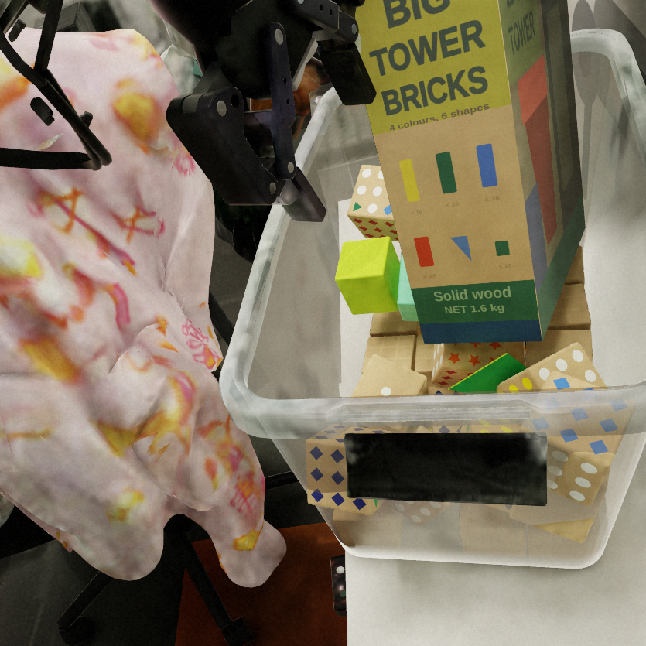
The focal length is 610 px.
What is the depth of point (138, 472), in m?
0.53
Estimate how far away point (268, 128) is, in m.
0.30
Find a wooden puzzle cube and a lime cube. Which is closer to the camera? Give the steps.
Wooden puzzle cube: at (584, 471), depth ≈ 37.6 cm
Lime cube: at (375, 288), depth ≈ 61.5 cm
Depths: 37.6 < 61.5
Answer: wooden puzzle cube
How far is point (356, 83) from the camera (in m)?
0.36
